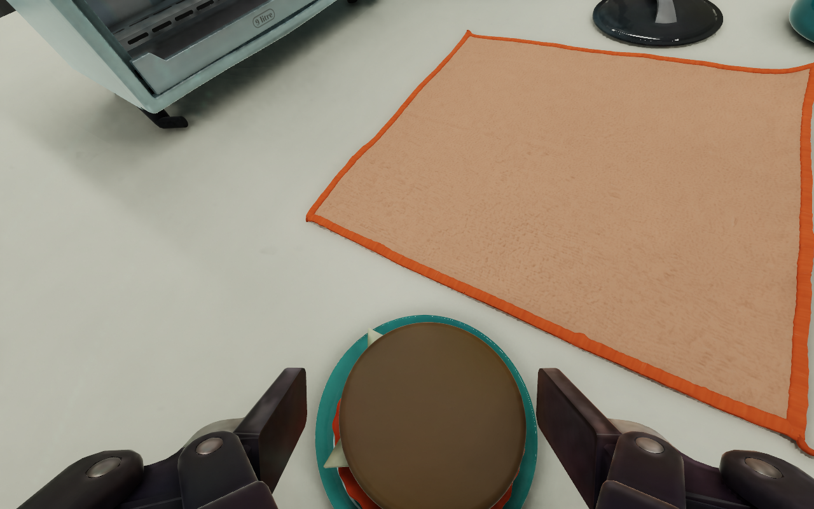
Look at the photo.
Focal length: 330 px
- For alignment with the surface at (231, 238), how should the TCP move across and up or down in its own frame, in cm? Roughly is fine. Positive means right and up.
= (-13, 5)
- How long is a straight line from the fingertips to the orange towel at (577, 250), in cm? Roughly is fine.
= 13
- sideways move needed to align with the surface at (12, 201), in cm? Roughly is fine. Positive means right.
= -36
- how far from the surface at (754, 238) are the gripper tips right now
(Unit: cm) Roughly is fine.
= 21
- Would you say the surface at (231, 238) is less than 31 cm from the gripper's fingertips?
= Yes
